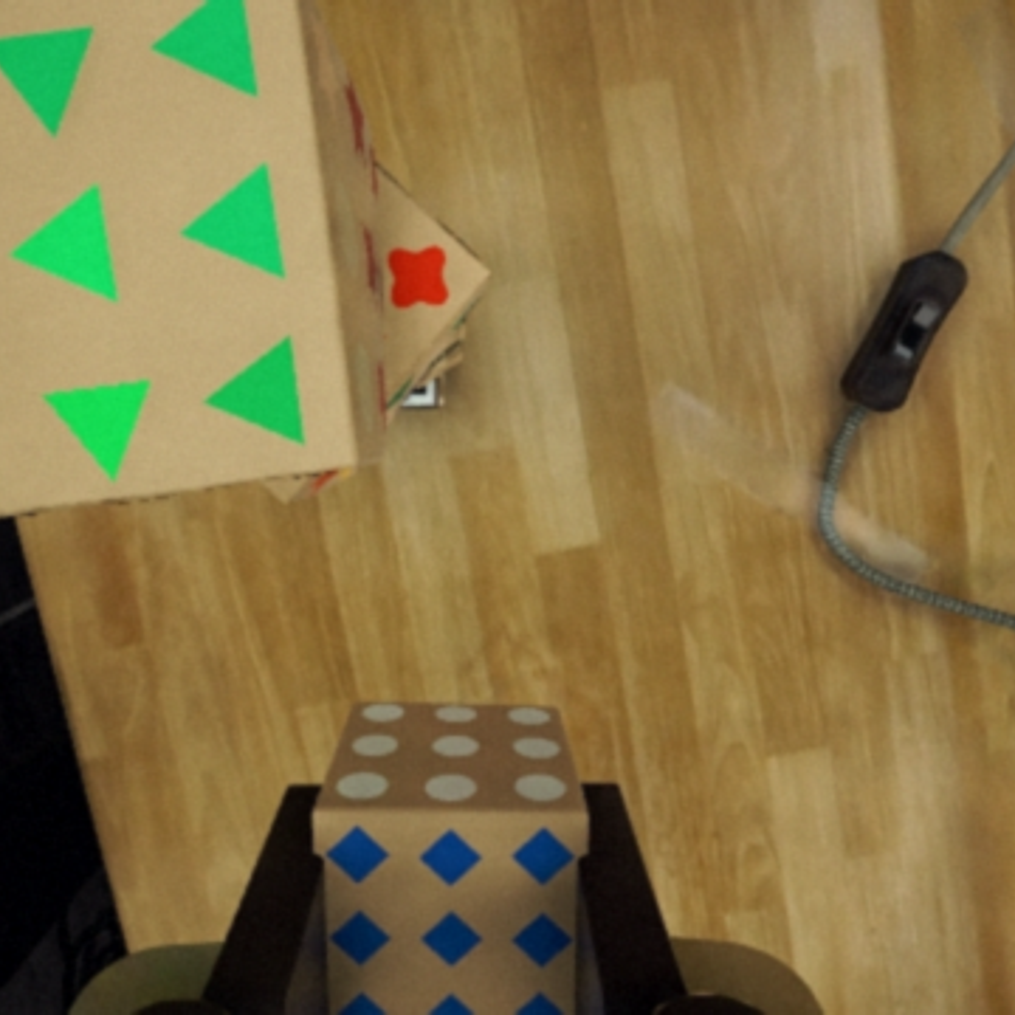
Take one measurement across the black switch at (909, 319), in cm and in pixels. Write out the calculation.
True size: about 6.1 cm
Edge pixels: (864, 408), (944, 253)
Size in pixels = sqrt((944 - 864)^2 + (408 - 253)^2) = 174 px
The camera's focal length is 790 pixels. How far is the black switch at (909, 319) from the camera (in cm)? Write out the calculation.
Distance = focal length * true size / size in pixels = 790 * 6.1 / 174 = 27.7 cm
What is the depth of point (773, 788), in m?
0.333
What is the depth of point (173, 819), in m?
0.336
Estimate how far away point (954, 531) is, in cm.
31.8
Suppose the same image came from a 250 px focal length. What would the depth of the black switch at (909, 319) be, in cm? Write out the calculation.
Distance = focal length * true size / size in pixels = 250 * 6.1 / 174 = 8.8 cm
